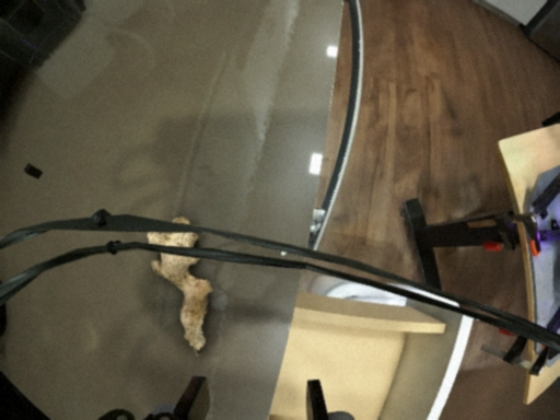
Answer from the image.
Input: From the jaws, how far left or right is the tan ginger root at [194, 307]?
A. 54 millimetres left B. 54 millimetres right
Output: A. 54 millimetres left
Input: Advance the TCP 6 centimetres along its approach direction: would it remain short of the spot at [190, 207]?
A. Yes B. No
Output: A. Yes
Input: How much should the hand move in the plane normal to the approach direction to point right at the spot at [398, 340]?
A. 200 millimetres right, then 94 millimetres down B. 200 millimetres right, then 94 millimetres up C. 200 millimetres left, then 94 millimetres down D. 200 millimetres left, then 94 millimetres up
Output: A. 200 millimetres right, then 94 millimetres down
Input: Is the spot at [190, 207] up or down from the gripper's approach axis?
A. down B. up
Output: B. up
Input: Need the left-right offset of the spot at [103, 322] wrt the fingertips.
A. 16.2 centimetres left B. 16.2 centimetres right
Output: A. 16.2 centimetres left
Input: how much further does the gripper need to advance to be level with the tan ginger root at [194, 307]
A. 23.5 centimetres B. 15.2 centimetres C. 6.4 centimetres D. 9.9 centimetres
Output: C. 6.4 centimetres
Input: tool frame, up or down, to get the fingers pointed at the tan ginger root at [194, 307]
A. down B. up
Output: B. up
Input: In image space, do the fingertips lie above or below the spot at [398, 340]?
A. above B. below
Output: B. below
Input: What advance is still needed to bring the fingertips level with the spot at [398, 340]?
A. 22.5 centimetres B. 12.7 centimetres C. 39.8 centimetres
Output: A. 22.5 centimetres
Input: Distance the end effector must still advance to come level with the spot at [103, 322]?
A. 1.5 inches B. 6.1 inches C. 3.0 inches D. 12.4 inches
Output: C. 3.0 inches
